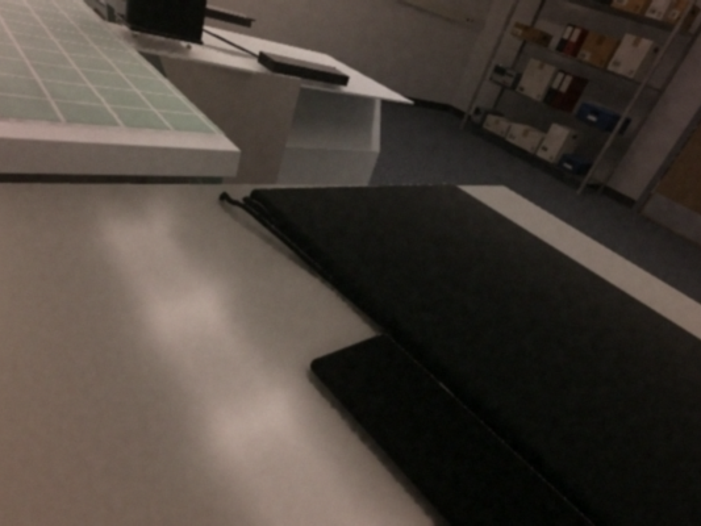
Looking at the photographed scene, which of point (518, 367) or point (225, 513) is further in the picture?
point (518, 367)

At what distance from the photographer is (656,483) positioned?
0.239m

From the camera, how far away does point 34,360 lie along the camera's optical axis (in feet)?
0.661

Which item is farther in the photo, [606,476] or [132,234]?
[132,234]

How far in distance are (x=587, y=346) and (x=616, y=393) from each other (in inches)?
1.78

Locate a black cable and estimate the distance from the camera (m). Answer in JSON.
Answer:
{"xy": [287, 241], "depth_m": 0.338}

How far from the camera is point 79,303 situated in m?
0.237

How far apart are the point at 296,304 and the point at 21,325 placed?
0.454 ft

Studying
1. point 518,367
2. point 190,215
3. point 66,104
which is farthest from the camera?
point 66,104

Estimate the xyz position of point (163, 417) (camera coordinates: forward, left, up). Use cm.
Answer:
(19.8, 7.7, -6.4)

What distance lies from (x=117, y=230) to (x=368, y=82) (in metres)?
1.037

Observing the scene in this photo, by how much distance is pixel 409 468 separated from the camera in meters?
0.207

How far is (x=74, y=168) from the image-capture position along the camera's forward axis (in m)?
0.333

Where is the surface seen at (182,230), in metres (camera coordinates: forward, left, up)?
(0.322, 0.113, 0.022)

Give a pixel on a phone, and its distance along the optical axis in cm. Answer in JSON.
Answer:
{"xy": [409, 400], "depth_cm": 24.0}

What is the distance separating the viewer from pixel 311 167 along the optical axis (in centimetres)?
117.9

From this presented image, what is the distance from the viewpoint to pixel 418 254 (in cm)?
37.6

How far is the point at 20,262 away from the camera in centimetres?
24.8
